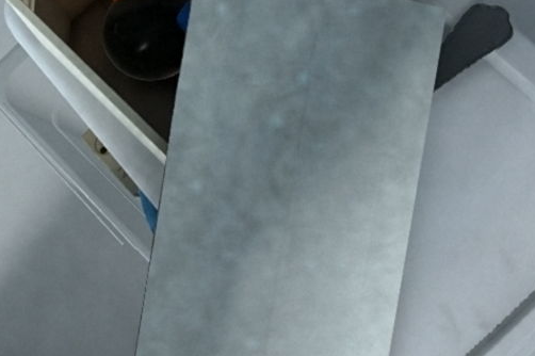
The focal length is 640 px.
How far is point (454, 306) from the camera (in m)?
0.303
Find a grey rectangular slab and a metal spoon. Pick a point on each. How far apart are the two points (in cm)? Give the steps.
Grey rectangular slab: at (352, 69), depth ≈ 27.7 cm
Metal spoon: at (488, 34), depth ≈ 32.8 cm
Offset across the image ≈ 8.3 cm
Depth offset = 32.8 - 27.7 = 5.1 cm
Straight-line distance = √(offset across the image² + depth offset²) = √(8.3² + 5.1²) = 9.7 cm
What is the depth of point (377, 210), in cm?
28.3
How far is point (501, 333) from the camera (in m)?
0.294
